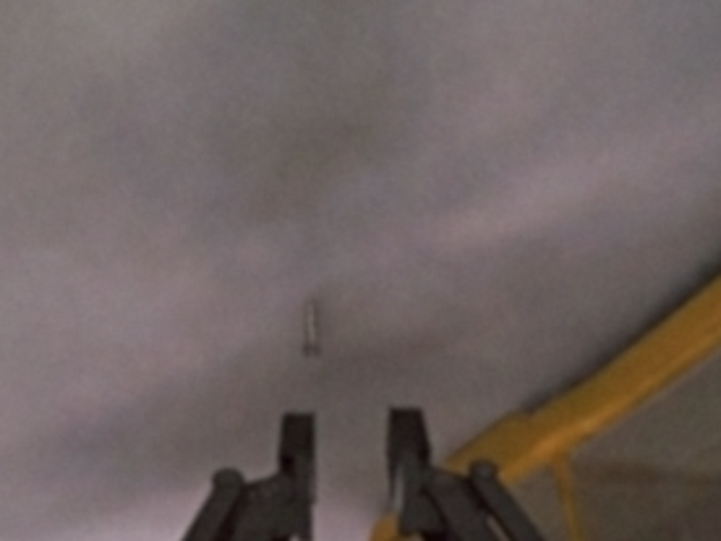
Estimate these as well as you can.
**What's the z-distance of the spot at pixel column 272, row 1 from the camera, in millimetres?**
127 millimetres

**what is distance of the spot at pixel column 82, row 131 to the camera
(Unit: millimetres)**
146 millimetres

**The spot at pixel column 6, row 534 further away than the spot at pixel column 620, row 179? Return a boolean.**
True

**Estimate how far from the lens the spot at pixel column 377, row 220 is. (Unit: millimetres)**
178 millimetres

**Find the depth of the spot at pixel column 121, row 84. (Unit: millimetres)**
138 millimetres

**quick q: the spot at pixel column 346, row 469 under 630 millimetres from the cam? Return a boolean.**
True

